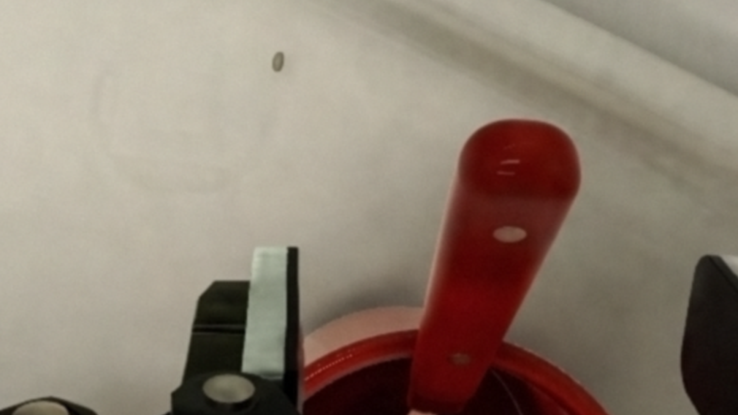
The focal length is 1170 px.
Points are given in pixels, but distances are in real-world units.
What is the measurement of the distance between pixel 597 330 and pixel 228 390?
0.212 metres

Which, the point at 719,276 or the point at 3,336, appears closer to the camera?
the point at 719,276

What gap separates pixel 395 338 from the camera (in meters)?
0.232

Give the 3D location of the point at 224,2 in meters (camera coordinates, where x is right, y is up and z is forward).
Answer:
(-0.038, 0.054, 0.307)

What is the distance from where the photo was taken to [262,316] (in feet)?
0.462

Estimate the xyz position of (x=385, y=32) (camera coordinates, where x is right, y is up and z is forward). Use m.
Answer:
(0.004, 0.046, 0.309)

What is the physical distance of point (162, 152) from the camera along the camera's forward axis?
0.308 meters

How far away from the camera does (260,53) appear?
308 mm

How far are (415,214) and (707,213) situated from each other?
0.077 meters

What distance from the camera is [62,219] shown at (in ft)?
1.007

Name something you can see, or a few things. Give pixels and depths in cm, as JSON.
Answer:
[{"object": "red-handled spoon", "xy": [501, 214], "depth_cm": 16.2}]

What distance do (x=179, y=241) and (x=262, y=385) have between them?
0.190 metres

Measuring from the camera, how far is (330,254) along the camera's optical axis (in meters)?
0.312

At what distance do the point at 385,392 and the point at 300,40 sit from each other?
96mm

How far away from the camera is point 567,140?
15.9 centimetres

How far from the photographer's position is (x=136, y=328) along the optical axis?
0.309 meters

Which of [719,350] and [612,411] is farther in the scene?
[612,411]
